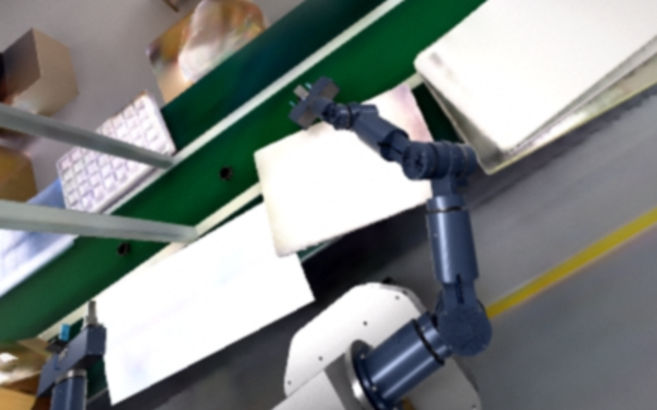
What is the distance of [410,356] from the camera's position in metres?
0.589

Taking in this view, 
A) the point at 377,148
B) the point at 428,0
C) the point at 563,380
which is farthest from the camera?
the point at 563,380

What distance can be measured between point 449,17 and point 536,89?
411 mm

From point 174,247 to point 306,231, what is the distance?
0.490 meters

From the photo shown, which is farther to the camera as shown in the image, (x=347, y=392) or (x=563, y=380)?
(x=563, y=380)

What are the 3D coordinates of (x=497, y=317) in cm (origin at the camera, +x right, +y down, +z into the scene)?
(71.2, 46.4, 122.5)

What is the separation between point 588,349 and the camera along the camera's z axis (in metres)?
1.084

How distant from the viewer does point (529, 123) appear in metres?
0.613

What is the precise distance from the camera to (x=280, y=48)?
1.087 metres

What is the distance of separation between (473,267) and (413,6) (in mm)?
848

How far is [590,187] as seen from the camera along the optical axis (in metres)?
1.148

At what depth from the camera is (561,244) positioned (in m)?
1.164

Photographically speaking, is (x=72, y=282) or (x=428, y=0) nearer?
(x=428, y=0)

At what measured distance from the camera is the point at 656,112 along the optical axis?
42.72 inches

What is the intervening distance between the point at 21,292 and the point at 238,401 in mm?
990

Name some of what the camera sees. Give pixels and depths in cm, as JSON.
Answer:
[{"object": "white rectangular sheet", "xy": [141, 338], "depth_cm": 108.1}]

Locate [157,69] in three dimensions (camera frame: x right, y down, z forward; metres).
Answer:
(-0.781, -0.648, 1.518)

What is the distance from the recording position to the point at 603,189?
1128 millimetres
